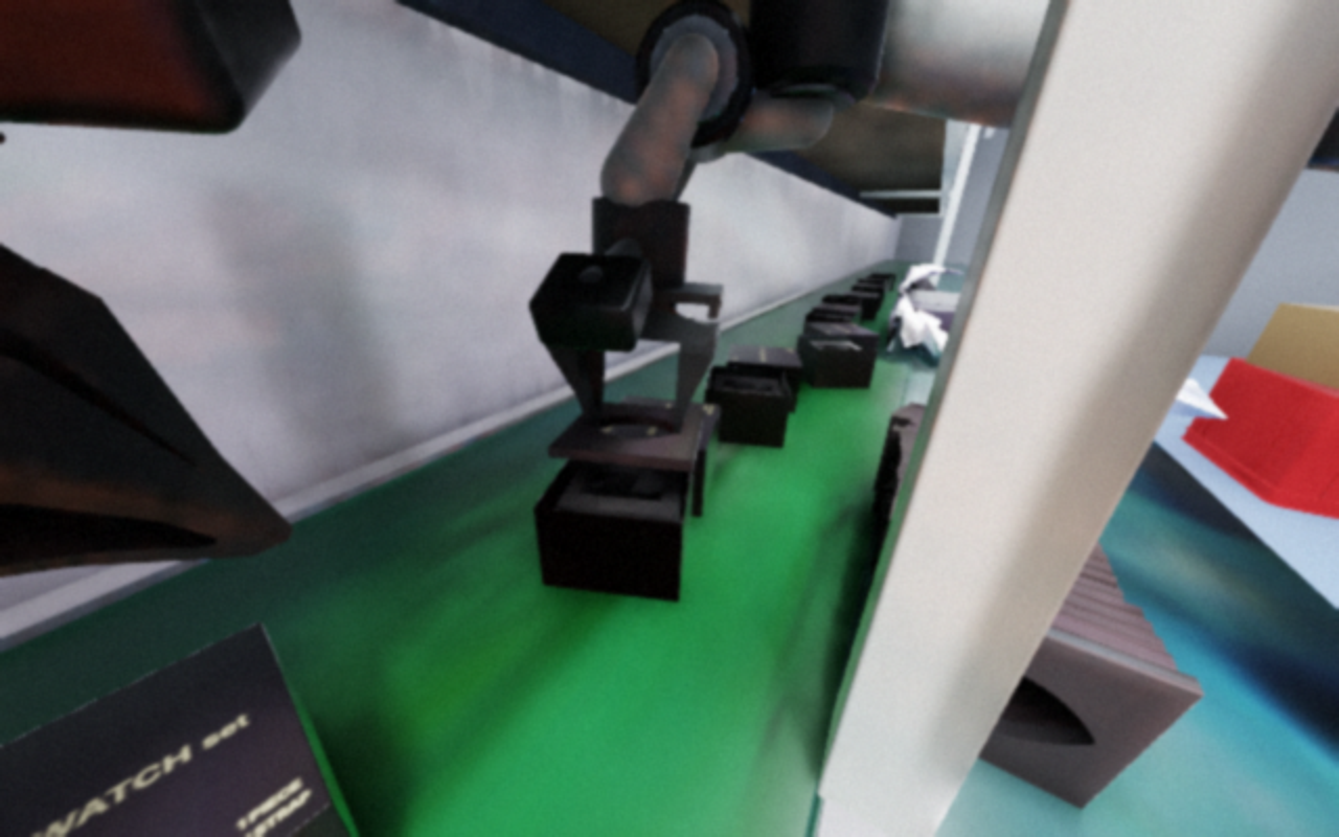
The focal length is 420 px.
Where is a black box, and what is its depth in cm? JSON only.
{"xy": [609, 553], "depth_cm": 26.7}
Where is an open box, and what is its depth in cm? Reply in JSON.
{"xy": [745, 430], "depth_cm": 47.7}
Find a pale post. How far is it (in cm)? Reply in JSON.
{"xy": [1063, 310], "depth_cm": 9.3}
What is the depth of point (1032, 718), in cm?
18.6
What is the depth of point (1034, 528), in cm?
10.9
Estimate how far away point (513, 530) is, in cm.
34.0
